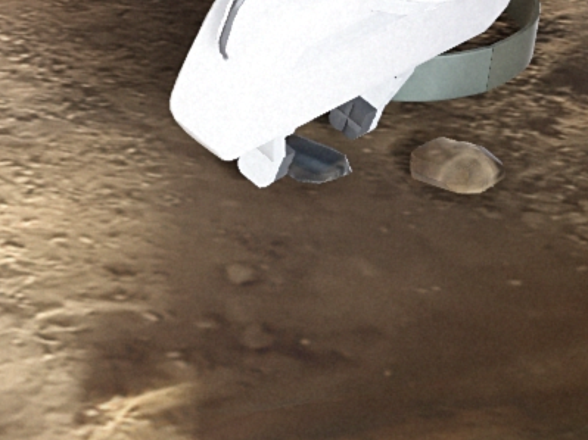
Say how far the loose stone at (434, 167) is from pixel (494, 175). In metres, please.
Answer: 0.030 m
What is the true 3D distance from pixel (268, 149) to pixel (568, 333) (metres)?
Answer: 0.154 m
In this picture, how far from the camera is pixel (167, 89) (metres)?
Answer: 1.131 m
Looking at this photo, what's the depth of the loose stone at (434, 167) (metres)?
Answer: 1.055 m
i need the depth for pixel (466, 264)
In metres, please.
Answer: 1.006 m
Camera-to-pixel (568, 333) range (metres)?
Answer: 0.965 m
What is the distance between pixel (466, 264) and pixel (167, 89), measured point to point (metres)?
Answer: 0.202 m
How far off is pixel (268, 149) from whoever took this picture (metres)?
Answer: 1.013 m
